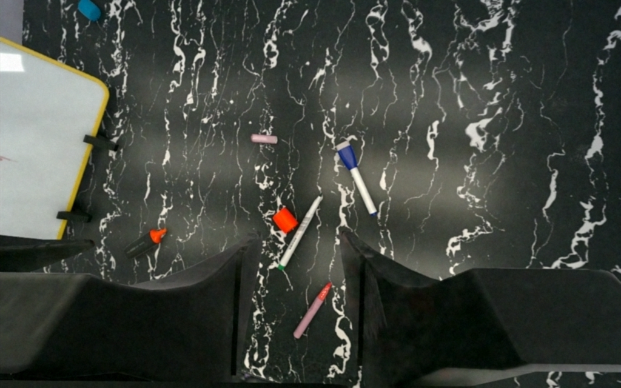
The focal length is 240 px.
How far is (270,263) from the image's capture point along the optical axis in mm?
384

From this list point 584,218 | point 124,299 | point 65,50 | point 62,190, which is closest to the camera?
point 124,299

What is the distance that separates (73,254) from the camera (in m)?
0.28

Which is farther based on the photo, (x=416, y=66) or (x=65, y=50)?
(x=65, y=50)

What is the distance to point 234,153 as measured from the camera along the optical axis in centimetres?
39.4

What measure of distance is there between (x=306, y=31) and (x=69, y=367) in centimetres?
42.6

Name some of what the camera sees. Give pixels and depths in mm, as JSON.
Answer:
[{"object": "orange pen cap", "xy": [290, 221], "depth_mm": 359}, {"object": "black highlighter pen", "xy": [139, 250], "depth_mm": 425}, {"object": "black support", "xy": [75, 217], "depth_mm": 447}, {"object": "pink pen", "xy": [304, 324], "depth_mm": 362}, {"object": "white pen", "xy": [296, 241], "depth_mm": 364}, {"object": "white marker", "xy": [355, 175], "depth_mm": 340}]

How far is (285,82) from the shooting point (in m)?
0.37

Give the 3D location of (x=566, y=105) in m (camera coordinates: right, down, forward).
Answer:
(0.312, -0.108, 0.292)

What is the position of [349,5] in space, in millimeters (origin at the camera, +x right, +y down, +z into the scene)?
(57, -273, 347)

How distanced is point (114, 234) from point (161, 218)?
0.363ft

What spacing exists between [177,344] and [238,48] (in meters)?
0.43

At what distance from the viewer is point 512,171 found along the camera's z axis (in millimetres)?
306

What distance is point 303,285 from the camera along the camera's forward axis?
1.223ft

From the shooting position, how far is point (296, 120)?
36.9 cm

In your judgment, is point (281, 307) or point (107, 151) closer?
point (281, 307)

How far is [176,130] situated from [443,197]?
0.44 metres

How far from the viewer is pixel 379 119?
341mm
